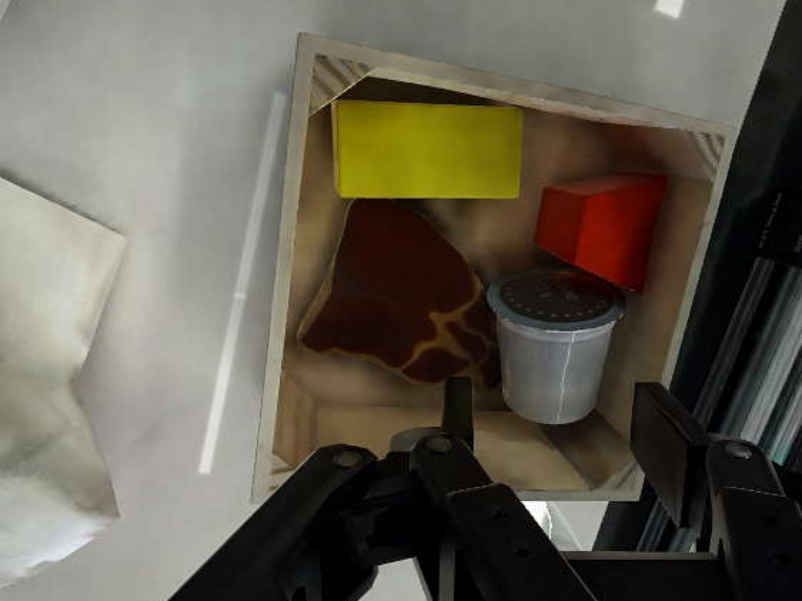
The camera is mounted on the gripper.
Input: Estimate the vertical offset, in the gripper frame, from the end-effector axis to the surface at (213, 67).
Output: up: 100 mm
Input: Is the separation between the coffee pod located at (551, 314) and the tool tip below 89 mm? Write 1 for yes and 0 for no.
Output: 1
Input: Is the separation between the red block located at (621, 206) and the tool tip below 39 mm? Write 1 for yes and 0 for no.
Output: 0
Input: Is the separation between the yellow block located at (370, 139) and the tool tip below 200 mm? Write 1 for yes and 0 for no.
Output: 1
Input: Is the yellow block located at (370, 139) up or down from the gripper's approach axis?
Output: up
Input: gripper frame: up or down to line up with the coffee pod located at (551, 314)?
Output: up
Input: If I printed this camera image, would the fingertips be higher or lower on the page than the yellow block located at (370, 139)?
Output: lower
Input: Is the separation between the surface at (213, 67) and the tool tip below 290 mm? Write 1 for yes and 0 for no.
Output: 1
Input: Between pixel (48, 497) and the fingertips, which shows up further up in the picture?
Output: the fingertips
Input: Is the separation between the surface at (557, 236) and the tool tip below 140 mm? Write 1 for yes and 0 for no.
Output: 1
